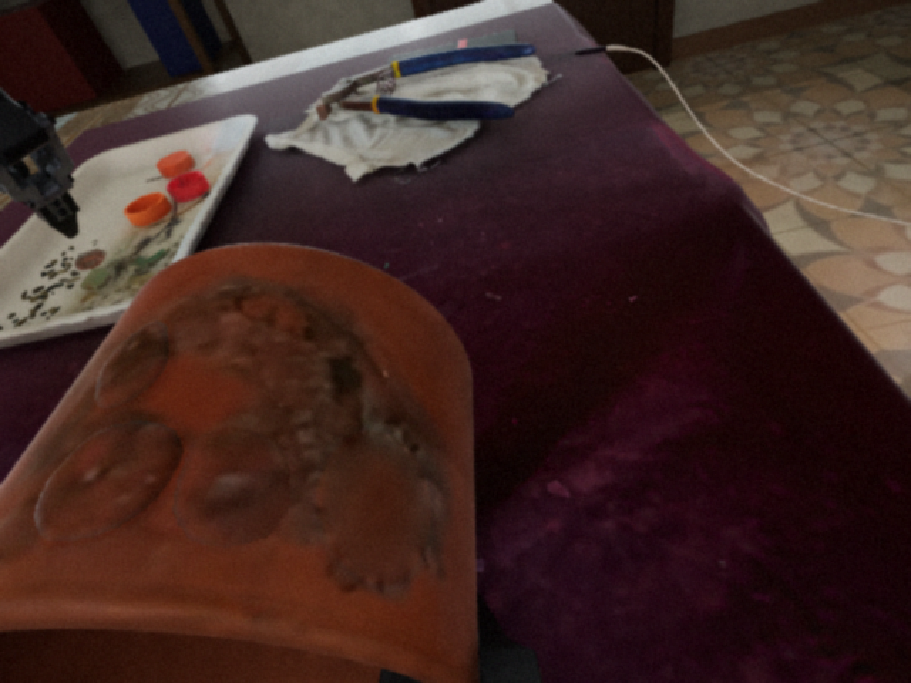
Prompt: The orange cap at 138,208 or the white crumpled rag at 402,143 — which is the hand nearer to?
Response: white crumpled rag

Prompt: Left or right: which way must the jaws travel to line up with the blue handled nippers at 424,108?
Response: left

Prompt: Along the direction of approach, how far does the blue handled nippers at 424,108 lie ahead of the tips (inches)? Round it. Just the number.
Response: 12

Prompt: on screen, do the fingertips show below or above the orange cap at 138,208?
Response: below

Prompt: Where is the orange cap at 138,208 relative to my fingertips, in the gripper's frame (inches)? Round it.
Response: 11 to the left, 6 up, 12 forward

